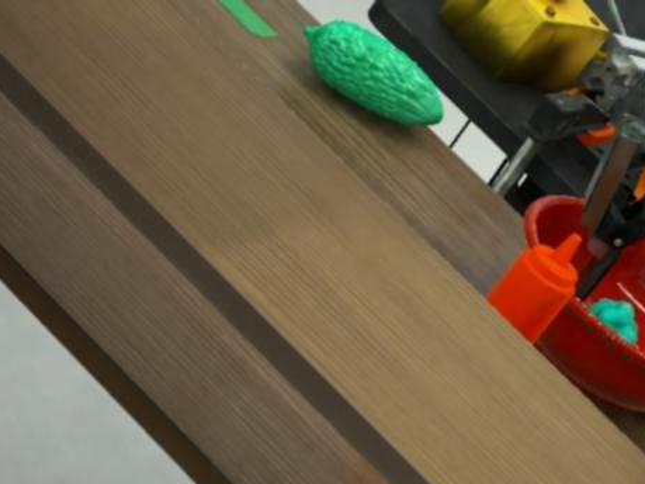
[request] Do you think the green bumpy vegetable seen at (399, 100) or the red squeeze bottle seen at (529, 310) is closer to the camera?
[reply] the red squeeze bottle
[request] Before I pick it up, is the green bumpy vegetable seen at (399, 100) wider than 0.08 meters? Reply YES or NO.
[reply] NO
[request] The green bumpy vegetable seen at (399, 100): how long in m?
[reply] 0.10 meters
